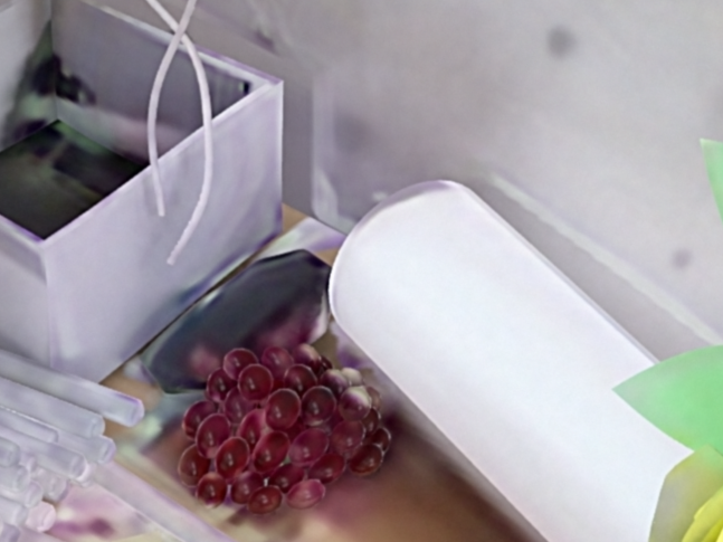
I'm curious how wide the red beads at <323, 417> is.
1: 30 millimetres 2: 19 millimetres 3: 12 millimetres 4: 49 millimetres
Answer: 4: 49 millimetres
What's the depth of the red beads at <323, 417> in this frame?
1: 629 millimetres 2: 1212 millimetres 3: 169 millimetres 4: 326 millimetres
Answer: 1: 629 millimetres
